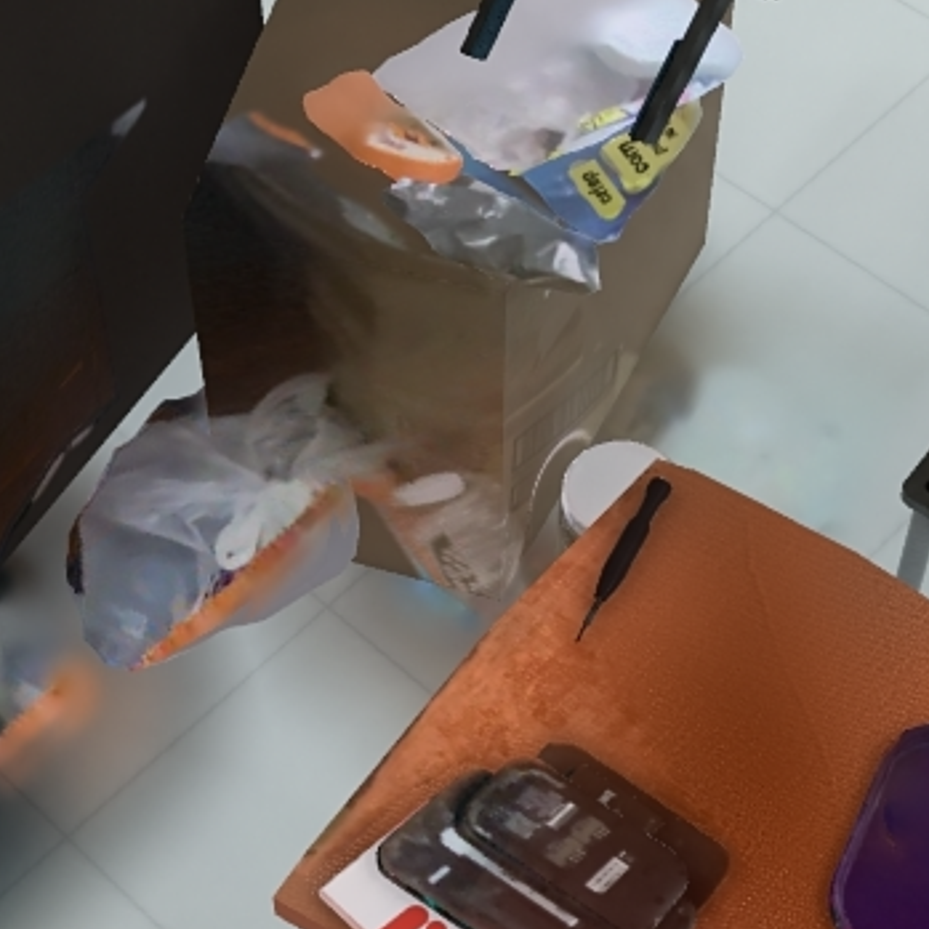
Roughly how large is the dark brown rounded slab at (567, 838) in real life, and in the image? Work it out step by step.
Real size: about 11.6 cm
Edge pixels: (484, 782), (670, 909)
Size in the image = sqrt((670 - 484)^2 + (909 - 782)^2) = 225 px
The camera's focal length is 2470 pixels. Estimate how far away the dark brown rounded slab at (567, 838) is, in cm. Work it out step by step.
Depth = focal length * real size / size in the image = 2470 * 11.6 / 225 = 127.3 cm
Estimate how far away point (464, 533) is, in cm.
198.2
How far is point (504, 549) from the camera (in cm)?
199.3
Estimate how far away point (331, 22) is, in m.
1.891
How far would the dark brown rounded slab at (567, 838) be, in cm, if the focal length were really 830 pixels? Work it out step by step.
Depth = focal length * real size / size in the image = 830 * 11.6 / 225 = 42.8 cm
